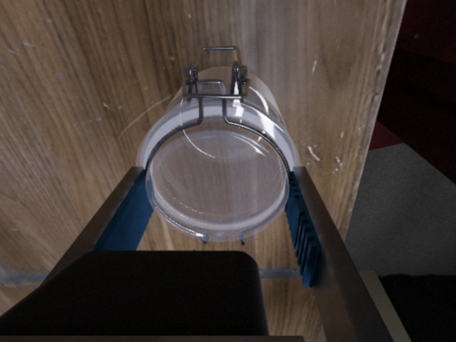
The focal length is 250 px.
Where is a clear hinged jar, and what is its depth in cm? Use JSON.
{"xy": [195, 163], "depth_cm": 10.7}
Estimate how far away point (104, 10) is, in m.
0.180
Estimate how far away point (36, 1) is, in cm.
17.7
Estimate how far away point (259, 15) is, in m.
0.182
